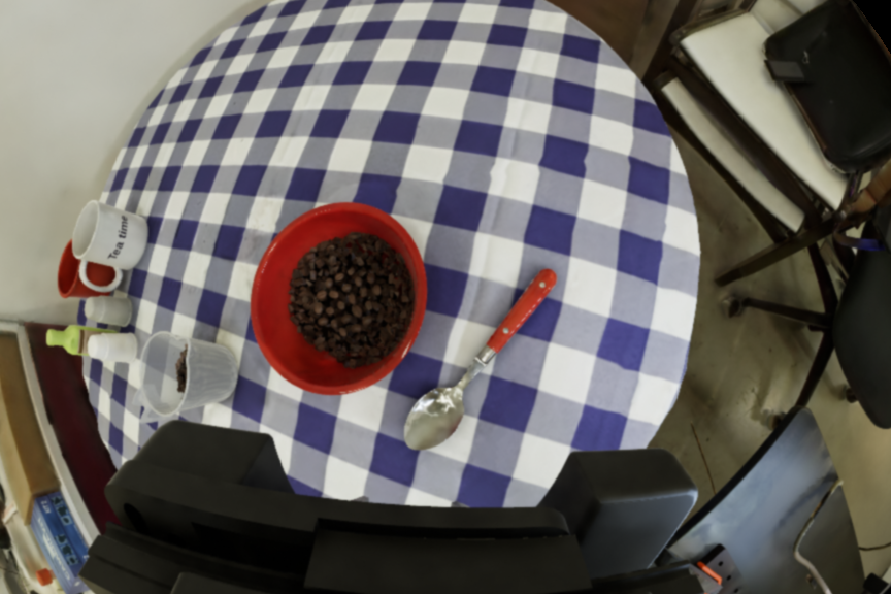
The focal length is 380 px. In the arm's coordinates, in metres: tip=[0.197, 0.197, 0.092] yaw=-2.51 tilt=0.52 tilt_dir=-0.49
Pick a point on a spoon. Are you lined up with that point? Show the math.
Spoon: pixel (427, 414)
Spot straight below the gripper: (461, 430)
Error right in the picture ~ -0.030 m
Error up in the picture ~ 0.013 m
Picture right, in the arm's axes = (cos(yaw), sin(yaw)) = (cos(-2.51), sin(-2.51)) = (-0.807, -0.590)
Picture up, in the arm's axes = (-sin(yaw), cos(yaw)) = (0.590, -0.807)
Move = error right * picture right + error up * picture up = -0.030 * (-0.807, -0.590) + 0.013 * (0.590, -0.807) = (0.032, 0.007) m
New position = tip + move = (0.197, 0.197) + (0.032, 0.007) = (0.229, 0.204) m
Length of the move = sqrt(0.032**2 + 0.007**2) = 0.033 m
Lined up (within 0.02 m)? 0.033 >= 0.02, so no
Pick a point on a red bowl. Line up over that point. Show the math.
Red bowl: pixel (268, 285)
Spot straight below the gripper: (461, 430)
Error right in the picture ~ -0.180 m
Error up in the picture ~ 0.120 m
Picture right, in the arm's axes = (cos(yaw), sin(yaw)) = (cos(-2.51), sin(-2.51)) = (-0.807, -0.590)
Picture up, in the arm's axes = (-sin(yaw), cos(yaw)) = (0.590, -0.807)
Move = error right * picture right + error up * picture up = -0.180 * (-0.807, -0.590) + 0.120 * (0.590, -0.807) = (0.216, 0.009) m
New position = tip + move = (0.197, 0.197) + (0.216, 0.009) = (0.413, 0.206) m
Length of the move = sqrt(0.216**2 + 0.009**2) = 0.216 m
Lined up before moving (within 0.02 m)? 0.216 >= 0.02, so no
